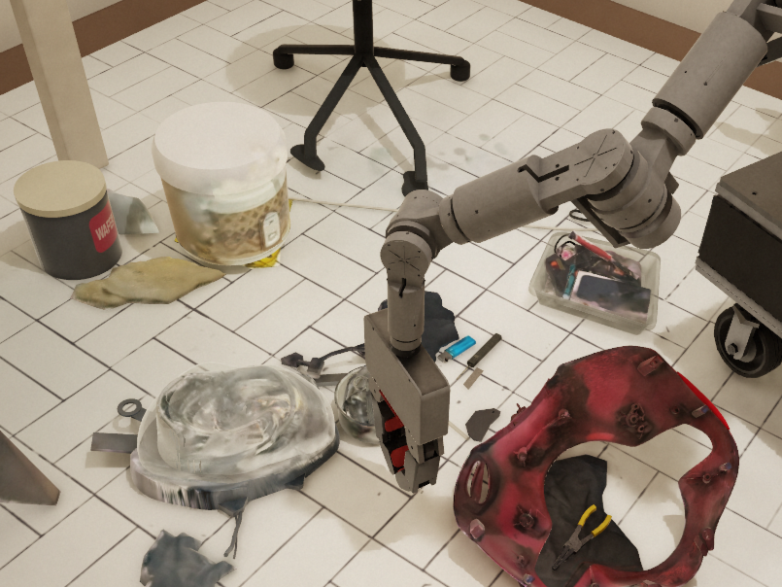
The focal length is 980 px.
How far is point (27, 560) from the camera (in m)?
1.468
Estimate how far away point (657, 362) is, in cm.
151.0
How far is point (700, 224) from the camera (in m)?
2.148
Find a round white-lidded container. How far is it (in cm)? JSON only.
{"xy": [229, 215], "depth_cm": 181.8}
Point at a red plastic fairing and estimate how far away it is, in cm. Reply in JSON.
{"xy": [623, 410], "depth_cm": 159.5}
